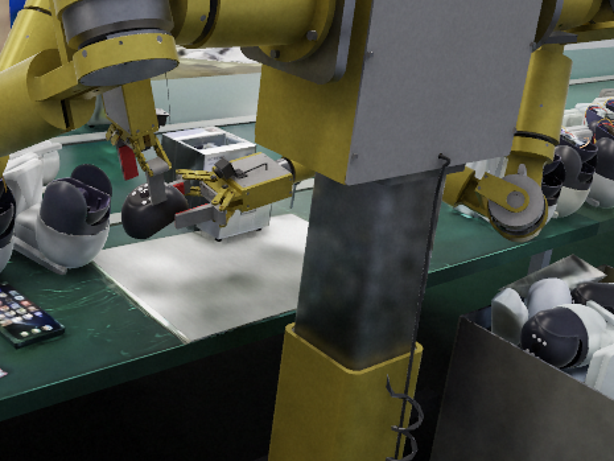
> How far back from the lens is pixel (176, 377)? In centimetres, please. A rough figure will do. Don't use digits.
Two hundred fifty-three centimetres
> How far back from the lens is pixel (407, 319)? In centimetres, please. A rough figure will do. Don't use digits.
One hundred seventeen centimetres
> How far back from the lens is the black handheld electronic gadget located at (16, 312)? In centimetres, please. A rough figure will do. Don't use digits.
One hundred twenty-three centimetres
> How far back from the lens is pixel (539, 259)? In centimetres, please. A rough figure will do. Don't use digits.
Two hundred seventy centimetres
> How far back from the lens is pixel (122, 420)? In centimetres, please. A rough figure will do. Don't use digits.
Two hundred thirty centimetres
